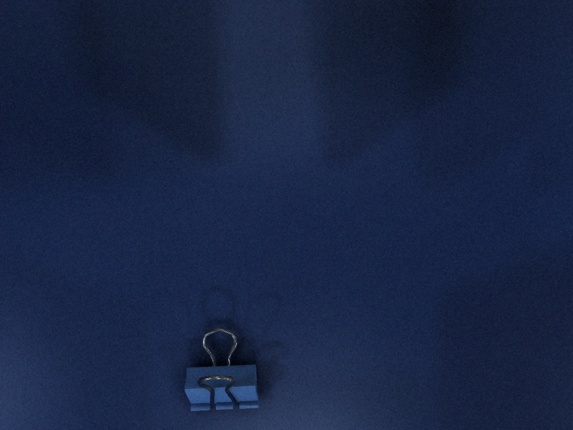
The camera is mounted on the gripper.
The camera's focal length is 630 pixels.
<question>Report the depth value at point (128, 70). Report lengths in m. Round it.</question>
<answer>approximately 0.11 m</answer>
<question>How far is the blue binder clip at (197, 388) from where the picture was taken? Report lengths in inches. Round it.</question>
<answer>approximately 5 in</answer>
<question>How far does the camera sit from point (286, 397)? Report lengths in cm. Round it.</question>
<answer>approximately 14 cm</answer>
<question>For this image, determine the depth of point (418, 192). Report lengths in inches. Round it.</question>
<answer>approximately 5 in</answer>
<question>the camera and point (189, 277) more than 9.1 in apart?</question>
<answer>nope</answer>
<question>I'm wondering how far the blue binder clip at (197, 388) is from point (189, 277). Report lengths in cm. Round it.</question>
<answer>approximately 2 cm</answer>
